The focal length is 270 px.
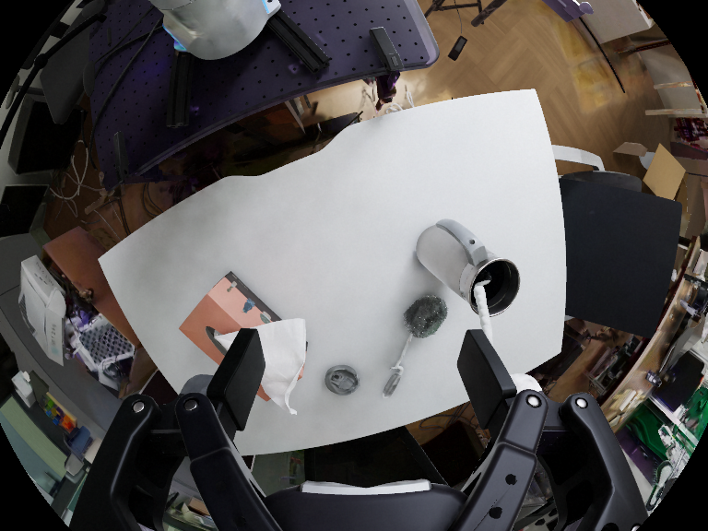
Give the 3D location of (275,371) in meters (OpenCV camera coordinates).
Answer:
(-0.130, 0.174, 0.404)

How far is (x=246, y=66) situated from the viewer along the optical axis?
1.079 feet

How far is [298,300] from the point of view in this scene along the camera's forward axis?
55.4cm

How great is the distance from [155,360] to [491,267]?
866mm

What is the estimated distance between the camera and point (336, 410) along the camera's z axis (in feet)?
2.173

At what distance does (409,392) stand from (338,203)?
520mm

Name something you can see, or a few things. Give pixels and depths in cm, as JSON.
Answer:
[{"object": "bottle brush", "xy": [482, 274], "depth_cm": 34.4}, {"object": "grey brush", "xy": [433, 315], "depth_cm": 52.8}, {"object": "grey flask lid", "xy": [340, 381], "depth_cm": 61.2}]

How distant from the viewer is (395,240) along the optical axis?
1.728 feet

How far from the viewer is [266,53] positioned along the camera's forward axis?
0.325 m

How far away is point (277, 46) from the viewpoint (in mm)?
323

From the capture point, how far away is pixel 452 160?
483mm

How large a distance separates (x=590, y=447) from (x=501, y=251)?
0.583 metres

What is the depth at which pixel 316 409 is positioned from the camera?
658 mm

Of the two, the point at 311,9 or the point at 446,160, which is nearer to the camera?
the point at 311,9

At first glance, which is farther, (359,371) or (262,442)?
(262,442)

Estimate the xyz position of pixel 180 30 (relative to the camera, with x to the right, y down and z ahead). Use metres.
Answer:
(-0.238, -0.321, 0.207)

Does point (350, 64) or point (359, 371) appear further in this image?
point (359, 371)

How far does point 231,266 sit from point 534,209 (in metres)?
0.697
